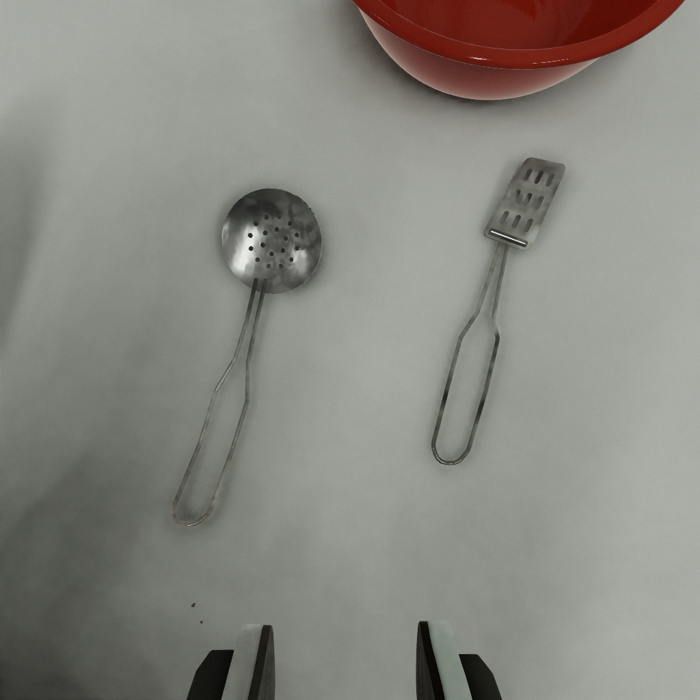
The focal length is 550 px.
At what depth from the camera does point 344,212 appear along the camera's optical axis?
0.263 m

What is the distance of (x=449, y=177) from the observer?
267 millimetres

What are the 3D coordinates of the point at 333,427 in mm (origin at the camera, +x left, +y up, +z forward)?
(7, -33, 236)

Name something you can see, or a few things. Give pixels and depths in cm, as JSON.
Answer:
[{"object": "small slotted steel turner", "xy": [494, 227], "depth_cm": 25.6}, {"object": "small steel skimmer", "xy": [238, 235], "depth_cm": 24.9}]

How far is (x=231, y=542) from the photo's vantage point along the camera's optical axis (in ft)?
0.735

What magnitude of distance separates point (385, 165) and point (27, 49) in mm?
198

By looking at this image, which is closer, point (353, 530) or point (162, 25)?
point (353, 530)

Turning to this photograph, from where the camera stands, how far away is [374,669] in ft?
0.695

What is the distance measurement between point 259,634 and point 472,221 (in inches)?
8.08

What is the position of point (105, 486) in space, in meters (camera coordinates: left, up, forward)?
(0.102, -0.057, 0.230)

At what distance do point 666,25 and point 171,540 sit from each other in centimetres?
35.1

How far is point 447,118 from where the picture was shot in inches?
10.86

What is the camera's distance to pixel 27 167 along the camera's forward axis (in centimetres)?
27.0

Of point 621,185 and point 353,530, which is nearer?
point 353,530

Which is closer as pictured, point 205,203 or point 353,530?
point 353,530

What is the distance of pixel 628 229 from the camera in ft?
0.852

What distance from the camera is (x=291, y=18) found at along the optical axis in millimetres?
292

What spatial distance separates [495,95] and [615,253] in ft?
0.301
